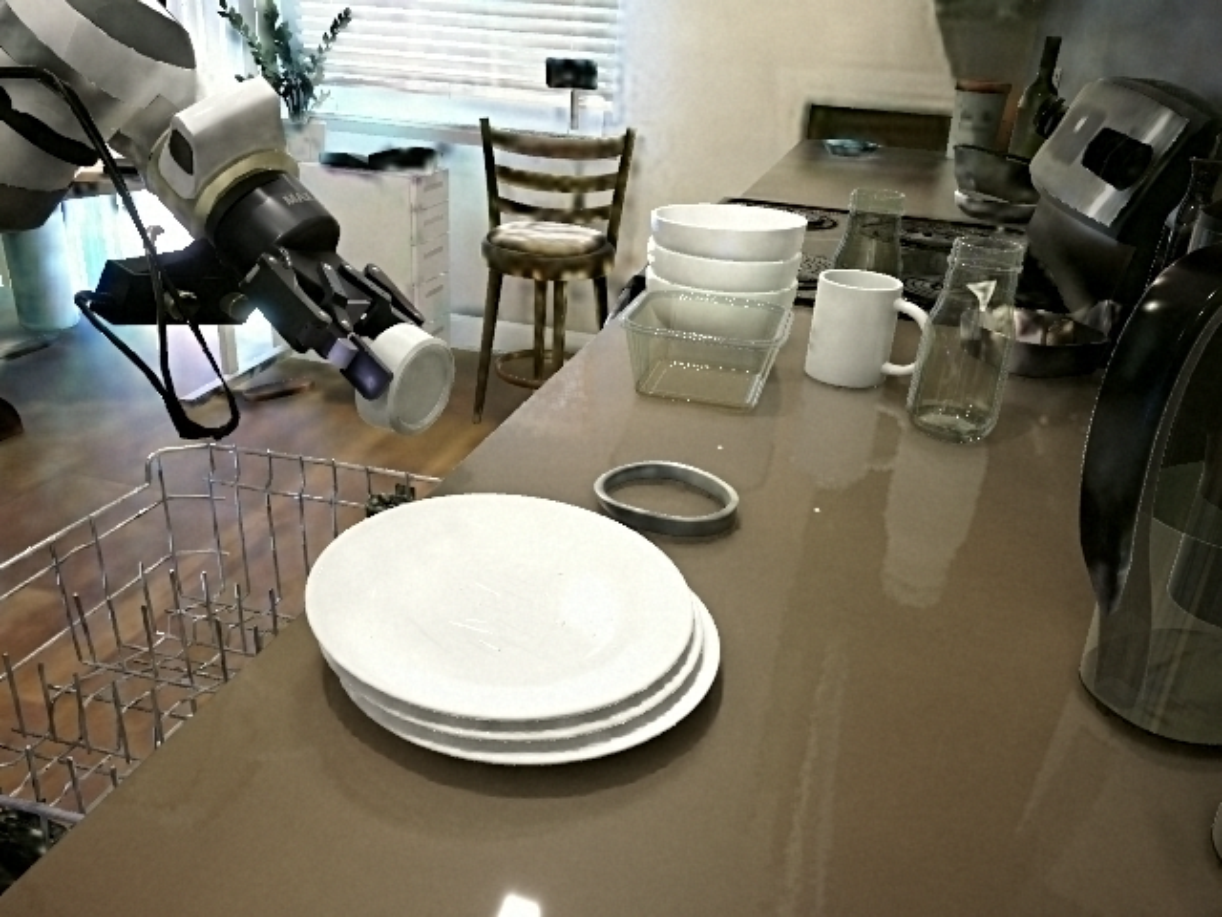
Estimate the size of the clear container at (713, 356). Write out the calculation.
Real size ≈ 13.1 cm
Opposite edges: (626, 339), (775, 360)
Apparent size = √((775 − 626)² + (360 − 339)²) = 150 px
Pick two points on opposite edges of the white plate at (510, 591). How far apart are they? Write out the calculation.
Real size ≈ 19.6 cm
Opposite edges: (305, 608), (693, 608)
Apparent size = 693 − 305 = 388 px
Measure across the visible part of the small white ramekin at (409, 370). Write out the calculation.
Real size ≈ 6.8 cm
Opposite edges: (390, 429), (423, 330)
Apparent size = √((423 − 390)² + (429 − 330)²) = 104 px
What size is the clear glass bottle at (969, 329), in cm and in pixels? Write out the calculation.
Real size ≈ 17.5 cm
Opposite edges: (945, 441), (990, 237)
Apparent size = √((990 − 945)² + (441 − 237)²) = 209 px
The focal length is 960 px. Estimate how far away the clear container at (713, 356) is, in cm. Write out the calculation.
Depth = focal length × real size ÷ apparent size = 960 × 13.1 ÷ 150 = 83.8 cm
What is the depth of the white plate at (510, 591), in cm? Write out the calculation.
Depth = focal length × real size ÷ apparent size = 960 × 19.6 ÷ 388 = 48.5 cm
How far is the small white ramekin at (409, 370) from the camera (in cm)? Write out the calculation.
Depth = focal length × real size ÷ apparent size = 960 × 6.8 ÷ 104 = 62.8 cm
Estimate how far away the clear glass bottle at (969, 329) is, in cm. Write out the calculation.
Depth = focal length × real size ÷ apparent size = 960 × 17.5 ÷ 209 = 80.4 cm
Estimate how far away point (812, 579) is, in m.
0.609
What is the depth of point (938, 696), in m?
0.509
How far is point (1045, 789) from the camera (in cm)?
44.9
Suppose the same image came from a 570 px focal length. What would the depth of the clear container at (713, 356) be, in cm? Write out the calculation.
Depth = focal length × real size ÷ apparent size = 570 × 13.1 ÷ 150 = 49.8 cm
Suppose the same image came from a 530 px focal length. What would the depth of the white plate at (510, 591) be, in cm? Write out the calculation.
Depth = focal length × real size ÷ apparent size = 530 × 19.6 ÷ 388 = 26.8 cm
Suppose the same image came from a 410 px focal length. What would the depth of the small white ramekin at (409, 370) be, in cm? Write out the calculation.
Depth = focal length × real size ÷ apparent size = 410 × 6.8 ÷ 104 = 26.8 cm
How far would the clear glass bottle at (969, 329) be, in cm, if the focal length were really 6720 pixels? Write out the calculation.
Depth = focal length × real size ÷ apparent size = 6720 × 17.5 ÷ 209 = 562.7 cm
